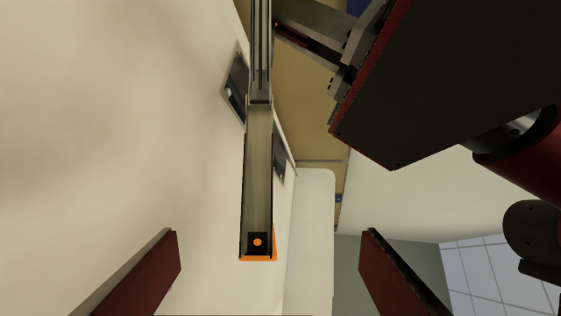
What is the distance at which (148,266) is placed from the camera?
3.00 inches

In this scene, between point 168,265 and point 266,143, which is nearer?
point 168,265

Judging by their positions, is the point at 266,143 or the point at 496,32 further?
the point at 266,143

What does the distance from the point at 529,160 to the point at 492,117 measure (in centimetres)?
3.4

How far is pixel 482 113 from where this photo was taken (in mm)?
97

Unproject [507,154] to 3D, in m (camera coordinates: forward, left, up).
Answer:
(0.113, -0.130, 0.002)

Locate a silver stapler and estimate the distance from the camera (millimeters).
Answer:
(255, 233), 104 millimeters

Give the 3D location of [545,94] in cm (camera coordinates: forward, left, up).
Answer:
(7.7, -10.4, 2.5)

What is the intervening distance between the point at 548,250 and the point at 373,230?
181 mm

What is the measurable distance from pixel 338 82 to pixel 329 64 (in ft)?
0.048

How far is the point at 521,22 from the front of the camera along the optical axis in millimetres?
66

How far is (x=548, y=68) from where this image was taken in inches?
2.79

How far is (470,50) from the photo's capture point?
0.262 ft

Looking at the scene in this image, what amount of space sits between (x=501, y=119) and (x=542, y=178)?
4.5cm

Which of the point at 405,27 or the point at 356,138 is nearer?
the point at 405,27

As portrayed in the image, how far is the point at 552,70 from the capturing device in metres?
0.071

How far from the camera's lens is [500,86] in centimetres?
8.3

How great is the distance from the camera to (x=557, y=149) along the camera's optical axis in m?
0.096
